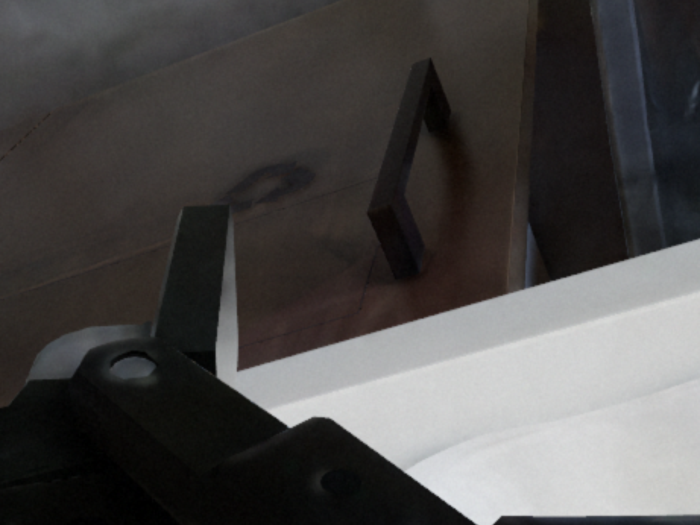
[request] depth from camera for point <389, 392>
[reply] 447mm.
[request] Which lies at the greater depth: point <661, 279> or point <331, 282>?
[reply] Point <331, 282>.
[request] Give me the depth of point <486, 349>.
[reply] 435mm.
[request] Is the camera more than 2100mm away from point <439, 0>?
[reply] No.
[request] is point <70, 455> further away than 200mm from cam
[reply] No.
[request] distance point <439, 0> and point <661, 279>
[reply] 620mm.
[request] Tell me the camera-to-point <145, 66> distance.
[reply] 1335mm.
